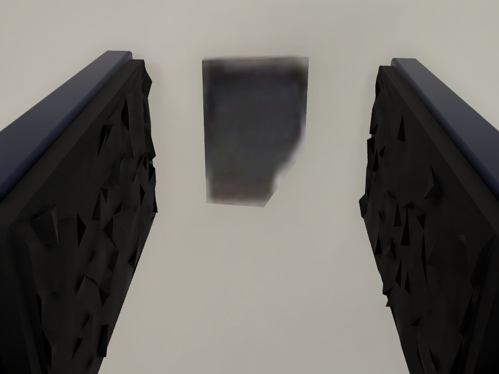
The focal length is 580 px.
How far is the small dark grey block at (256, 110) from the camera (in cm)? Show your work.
Physical span ≈ 2.5 cm
Edges: (255, 54), (259, 206)
Apparent span = √((259 - 255)² + (206 - 54)²) = 152 px
Distance = focal length · physical span / apparent span = 580 · 2.5 / 152 = 9.5 cm
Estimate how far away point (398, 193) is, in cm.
6.8
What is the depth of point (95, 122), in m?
0.060
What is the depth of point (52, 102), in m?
0.062
